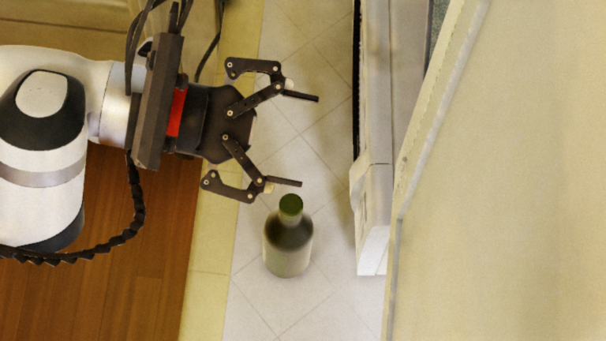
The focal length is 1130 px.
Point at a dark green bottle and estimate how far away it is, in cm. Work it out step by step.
Pixel: (299, 233)
Edge pixels: (262, 239), (311, 245)
Span in the image = √((311 - 262)² + (245 - 239)²) = 49 px
Actual span ≈ 6.5 cm
Depth = focal length · actual span / span in the image = 1130 · 6.5 / 49 = 149.9 cm
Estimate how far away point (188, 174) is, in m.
2.58
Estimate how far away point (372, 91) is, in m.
1.43
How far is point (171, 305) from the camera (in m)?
2.47
